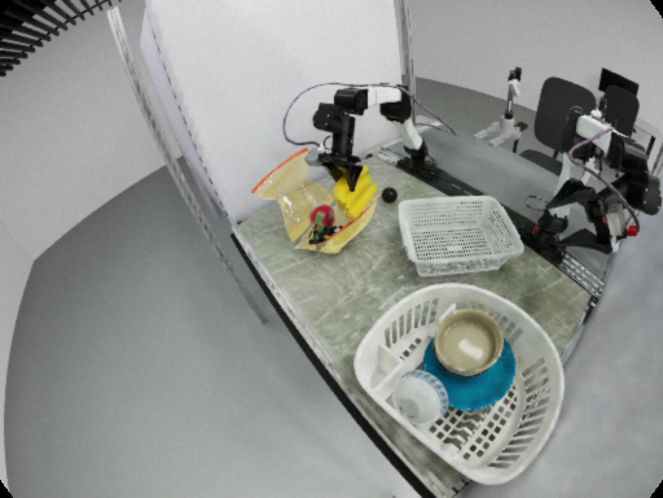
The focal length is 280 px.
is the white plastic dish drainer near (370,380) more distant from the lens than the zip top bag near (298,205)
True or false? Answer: false
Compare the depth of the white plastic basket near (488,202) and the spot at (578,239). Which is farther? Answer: white plastic basket near (488,202)
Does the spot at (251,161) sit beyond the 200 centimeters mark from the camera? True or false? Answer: false
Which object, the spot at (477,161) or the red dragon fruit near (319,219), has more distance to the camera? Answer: spot at (477,161)
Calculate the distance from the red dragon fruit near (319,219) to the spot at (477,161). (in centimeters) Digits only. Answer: 83.5
